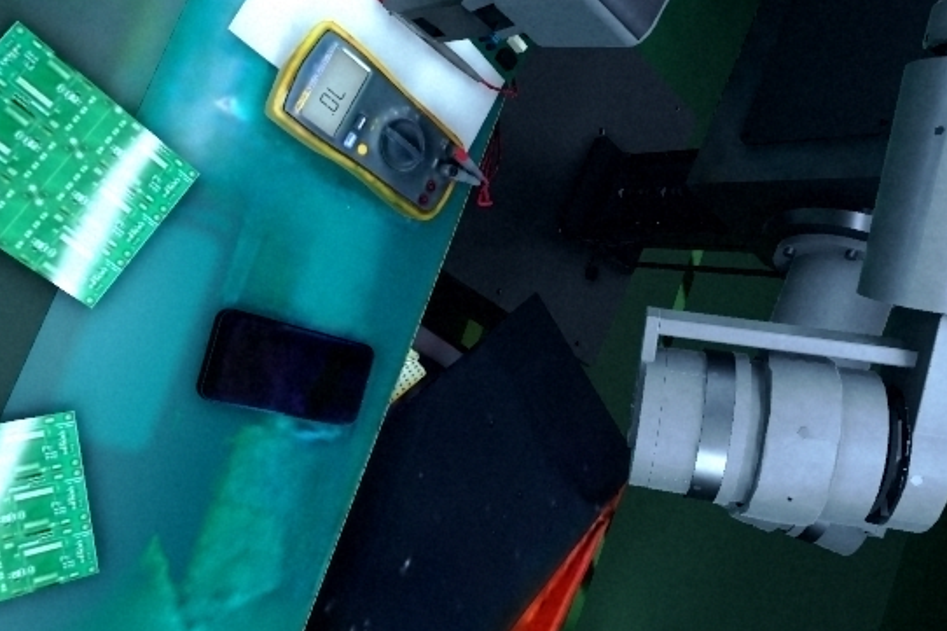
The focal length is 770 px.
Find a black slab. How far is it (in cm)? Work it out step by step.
Pixel: (283, 367)
Opposite edges: (206, 350), (364, 393)
Apparent size = √((364 - 206)² + (393 - 350)²) = 164 px
Real size ≈ 14.8 cm
Distance = focal length · real size / apparent size = 770 · 14.8 / 164 = 69.5 cm
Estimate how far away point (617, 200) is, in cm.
125.5
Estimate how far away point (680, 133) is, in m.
1.406
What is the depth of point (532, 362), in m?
1.035
